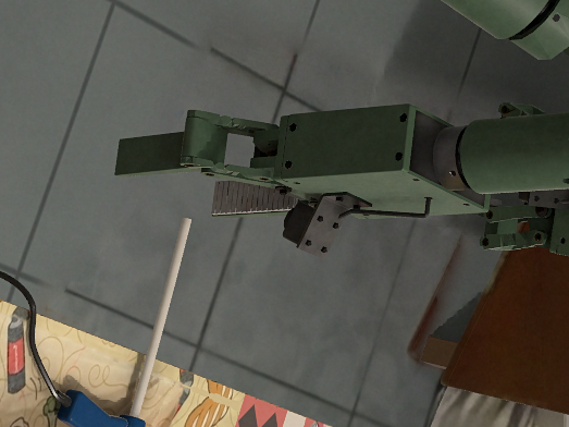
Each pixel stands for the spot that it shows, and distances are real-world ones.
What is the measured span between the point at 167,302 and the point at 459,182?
1.445 ft

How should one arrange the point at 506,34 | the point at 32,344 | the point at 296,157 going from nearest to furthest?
the point at 506,34, the point at 296,157, the point at 32,344

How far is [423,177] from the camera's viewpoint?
1466 millimetres

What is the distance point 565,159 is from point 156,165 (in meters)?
0.270

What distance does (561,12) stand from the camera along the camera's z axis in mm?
1374

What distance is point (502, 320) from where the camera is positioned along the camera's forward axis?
9.617ft

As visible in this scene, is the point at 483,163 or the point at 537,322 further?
the point at 537,322

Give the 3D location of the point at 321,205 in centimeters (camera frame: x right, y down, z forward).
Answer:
(2.2, -0.5, 152.3)

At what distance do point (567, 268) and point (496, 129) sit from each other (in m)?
1.579

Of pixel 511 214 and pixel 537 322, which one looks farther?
pixel 537 322

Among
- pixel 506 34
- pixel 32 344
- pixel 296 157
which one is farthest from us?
pixel 32 344

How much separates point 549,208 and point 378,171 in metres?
0.381

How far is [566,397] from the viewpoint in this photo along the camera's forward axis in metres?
3.053

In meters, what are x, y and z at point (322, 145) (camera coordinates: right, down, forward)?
(0.022, -0.040, 1.490)

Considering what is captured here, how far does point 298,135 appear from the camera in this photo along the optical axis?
150.3 centimetres

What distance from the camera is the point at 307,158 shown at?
149.4 centimetres

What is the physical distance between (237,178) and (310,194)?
0.045m

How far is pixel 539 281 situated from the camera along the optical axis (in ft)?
9.756

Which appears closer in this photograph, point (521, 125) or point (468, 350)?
point (521, 125)

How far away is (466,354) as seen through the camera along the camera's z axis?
9.478 feet

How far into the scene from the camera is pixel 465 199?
1500mm

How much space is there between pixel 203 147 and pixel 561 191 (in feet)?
1.208

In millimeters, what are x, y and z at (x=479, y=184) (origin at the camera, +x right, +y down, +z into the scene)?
(111, -16, 1462)
